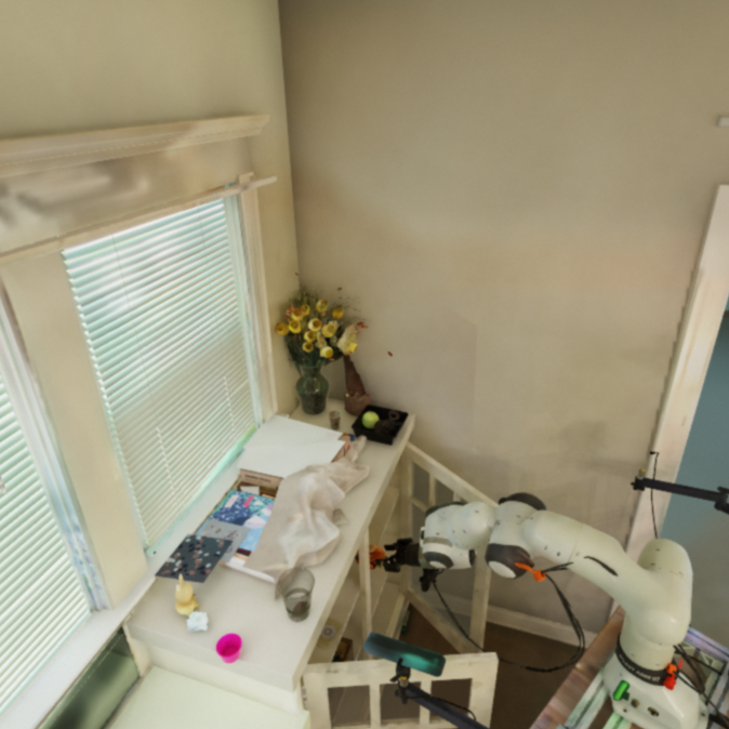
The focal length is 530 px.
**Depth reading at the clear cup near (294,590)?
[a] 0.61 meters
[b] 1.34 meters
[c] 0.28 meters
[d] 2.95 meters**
[b]

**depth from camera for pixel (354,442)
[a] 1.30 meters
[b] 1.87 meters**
[b]

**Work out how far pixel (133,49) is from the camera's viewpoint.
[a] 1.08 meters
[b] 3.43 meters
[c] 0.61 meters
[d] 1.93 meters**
[a]

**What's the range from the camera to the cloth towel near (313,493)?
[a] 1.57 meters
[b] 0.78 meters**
[a]

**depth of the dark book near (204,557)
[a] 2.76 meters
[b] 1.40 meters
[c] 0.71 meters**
[b]

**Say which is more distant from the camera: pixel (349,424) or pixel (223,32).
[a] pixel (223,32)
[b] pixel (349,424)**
[b]

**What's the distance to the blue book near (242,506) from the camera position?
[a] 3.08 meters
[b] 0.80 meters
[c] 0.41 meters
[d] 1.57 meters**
[d]

